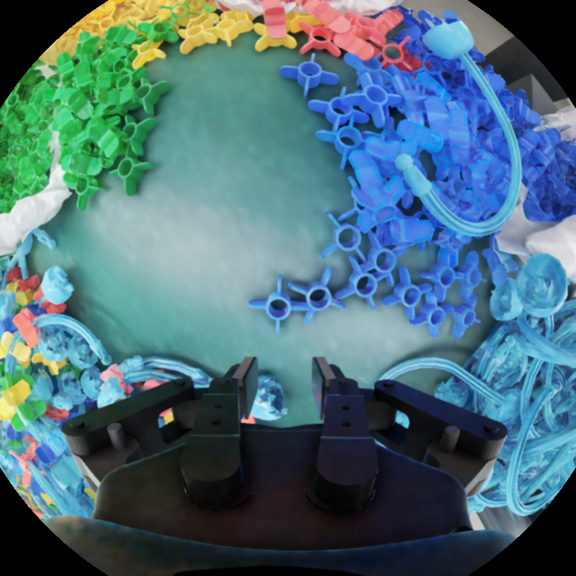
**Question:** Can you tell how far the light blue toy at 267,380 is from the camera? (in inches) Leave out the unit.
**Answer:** 9.3

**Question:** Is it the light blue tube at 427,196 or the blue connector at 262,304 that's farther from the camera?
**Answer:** blue connector

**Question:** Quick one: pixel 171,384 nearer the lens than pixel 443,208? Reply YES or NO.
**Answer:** YES

